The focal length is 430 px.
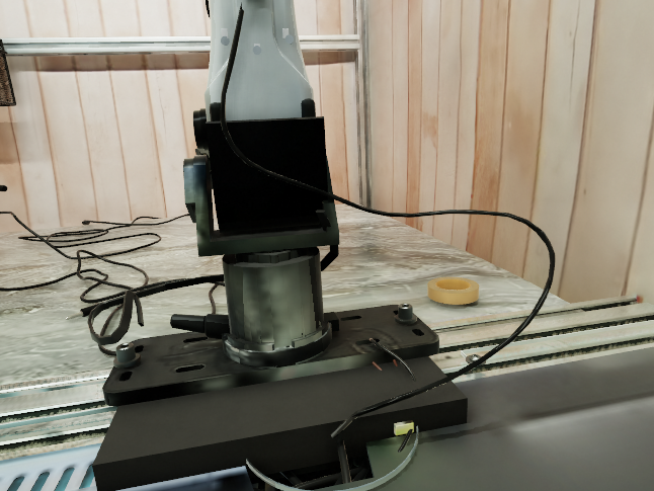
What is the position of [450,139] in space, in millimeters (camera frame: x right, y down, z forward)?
(201, -174, 704)

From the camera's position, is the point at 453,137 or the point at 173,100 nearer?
the point at 453,137

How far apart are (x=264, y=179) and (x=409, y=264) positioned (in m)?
0.305

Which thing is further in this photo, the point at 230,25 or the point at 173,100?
the point at 173,100

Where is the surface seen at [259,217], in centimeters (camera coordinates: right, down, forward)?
(-4.1, -1.7, 25.9)

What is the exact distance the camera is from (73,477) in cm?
20.4

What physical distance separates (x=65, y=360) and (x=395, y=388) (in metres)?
0.249

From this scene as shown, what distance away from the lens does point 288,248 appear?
0.251 metres

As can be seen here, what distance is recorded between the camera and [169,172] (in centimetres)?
99.7

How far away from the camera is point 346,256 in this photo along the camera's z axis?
0.564m

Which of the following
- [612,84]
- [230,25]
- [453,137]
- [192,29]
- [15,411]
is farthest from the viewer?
[192,29]

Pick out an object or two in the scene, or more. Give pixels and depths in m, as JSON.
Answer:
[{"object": "headphone cord", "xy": [85, 312], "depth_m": 0.401}]

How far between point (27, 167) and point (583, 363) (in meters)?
1.078

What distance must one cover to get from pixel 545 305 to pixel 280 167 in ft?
0.914

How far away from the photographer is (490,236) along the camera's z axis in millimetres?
603

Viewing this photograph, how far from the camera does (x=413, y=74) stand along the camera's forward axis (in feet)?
2.658

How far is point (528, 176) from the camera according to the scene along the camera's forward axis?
0.522 meters

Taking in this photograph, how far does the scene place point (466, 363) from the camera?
0.948 feet
